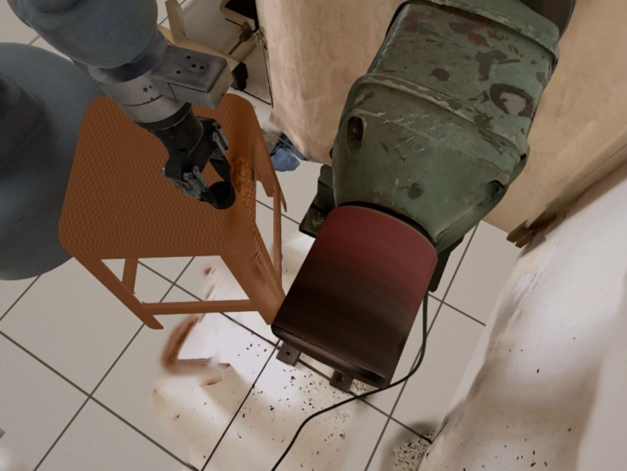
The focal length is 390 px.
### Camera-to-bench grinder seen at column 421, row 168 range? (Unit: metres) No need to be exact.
approximately 0.23 m

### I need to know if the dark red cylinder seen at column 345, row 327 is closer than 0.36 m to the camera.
yes

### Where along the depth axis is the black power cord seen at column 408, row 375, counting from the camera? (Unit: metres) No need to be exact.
approximately 0.83 m

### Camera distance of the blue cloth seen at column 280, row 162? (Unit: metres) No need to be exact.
approximately 1.13 m

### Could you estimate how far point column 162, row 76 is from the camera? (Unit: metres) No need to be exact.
approximately 0.34 m

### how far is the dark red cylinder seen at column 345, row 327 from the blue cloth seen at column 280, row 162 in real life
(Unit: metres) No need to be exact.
approximately 0.97 m

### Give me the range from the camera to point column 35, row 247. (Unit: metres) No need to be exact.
approximately 0.86 m

